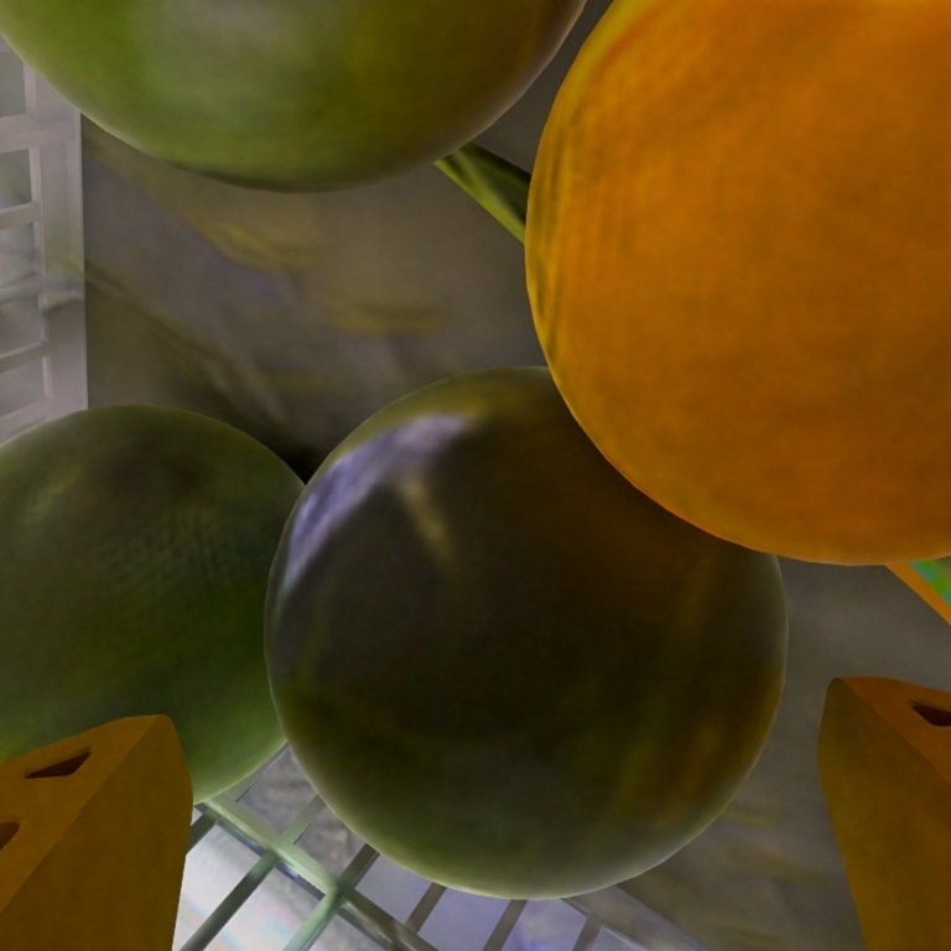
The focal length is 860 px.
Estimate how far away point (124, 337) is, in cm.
15.6
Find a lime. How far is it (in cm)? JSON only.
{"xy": [586, 618], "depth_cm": 7.3}
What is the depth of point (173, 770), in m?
0.093
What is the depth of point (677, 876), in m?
0.150
